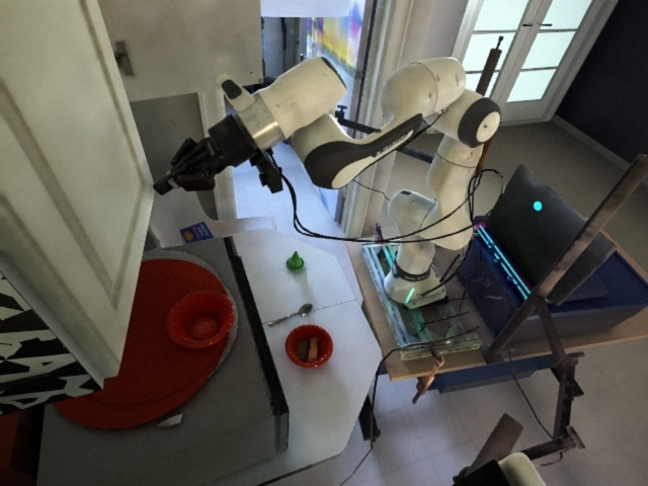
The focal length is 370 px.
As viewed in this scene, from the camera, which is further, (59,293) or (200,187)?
(200,187)

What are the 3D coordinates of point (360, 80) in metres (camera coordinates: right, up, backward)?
(0.194, 0.855, -1.936)

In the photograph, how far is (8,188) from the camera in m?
0.25

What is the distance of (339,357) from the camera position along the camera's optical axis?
1185 millimetres

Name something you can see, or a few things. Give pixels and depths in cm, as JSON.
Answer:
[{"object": "grey round placemat", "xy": [156, 255], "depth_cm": 101.4}, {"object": "grey box", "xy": [251, 421], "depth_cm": 75.1}, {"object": "red bowl", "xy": [192, 311], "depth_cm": 87.7}, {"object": "red place mat", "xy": [87, 414], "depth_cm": 72.0}]

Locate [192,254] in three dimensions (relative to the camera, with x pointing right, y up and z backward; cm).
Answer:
(-37.1, -3.3, -104.1)

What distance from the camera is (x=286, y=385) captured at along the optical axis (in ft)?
3.65

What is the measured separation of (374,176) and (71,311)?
2026 mm

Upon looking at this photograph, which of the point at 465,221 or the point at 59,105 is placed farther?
the point at 465,221

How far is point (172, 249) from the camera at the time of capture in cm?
104.8

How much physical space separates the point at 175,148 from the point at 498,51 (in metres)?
1.36

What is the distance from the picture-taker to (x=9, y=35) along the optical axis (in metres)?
0.26

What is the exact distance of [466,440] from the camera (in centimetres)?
172.6

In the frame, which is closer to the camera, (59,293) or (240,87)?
(59,293)

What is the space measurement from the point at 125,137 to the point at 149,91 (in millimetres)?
420

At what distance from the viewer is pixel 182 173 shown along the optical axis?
0.60 meters

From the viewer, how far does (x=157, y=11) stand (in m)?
0.76

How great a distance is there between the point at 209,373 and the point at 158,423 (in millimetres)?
129
